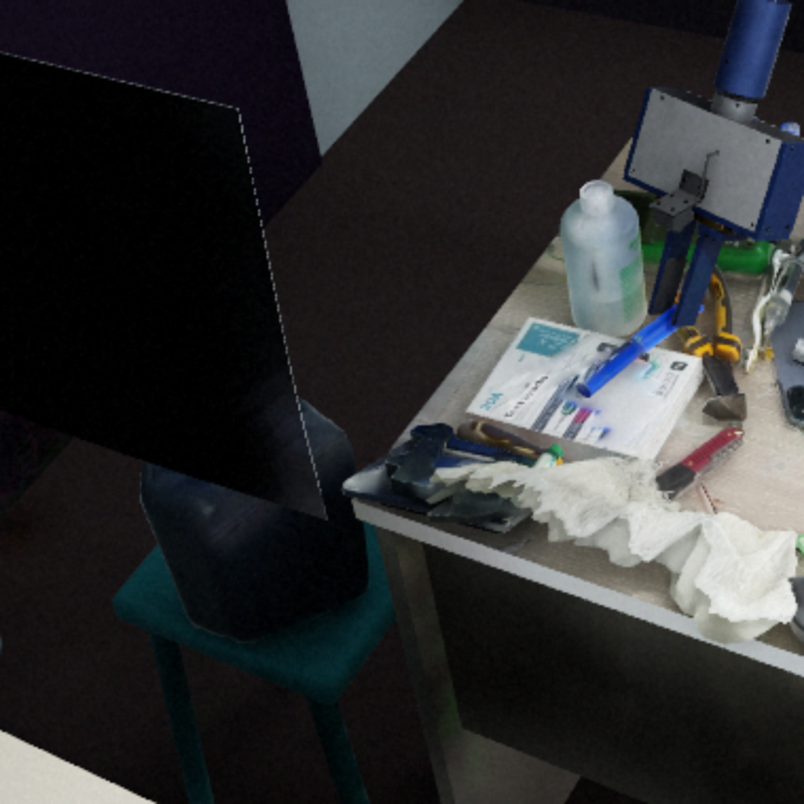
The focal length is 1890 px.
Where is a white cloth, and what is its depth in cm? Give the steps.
Position in the image: (601, 508)
Edge pixels: (503, 461), (795, 605)
Size in the image = sqrt((795 - 503)**2 + (605 - 461)**2) = 326 px
Physical size ~ 26.5 cm
Distance from the camera = focal length * physical size / size in the image = 1890 * 26.5 / 326 = 153.6 cm
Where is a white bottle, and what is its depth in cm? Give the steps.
Position in the image: (587, 242)
Edge pixels: (567, 272), (642, 263)
Size in the image = sqrt((642 - 567)**2 + (272 - 263)**2) = 76 px
Physical size ~ 6.9 cm
Distance from the camera = focal length * physical size / size in the image = 1890 * 6.9 / 76 = 171.6 cm
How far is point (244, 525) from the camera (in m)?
1.903
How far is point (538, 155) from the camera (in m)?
3.209
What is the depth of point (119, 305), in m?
1.656
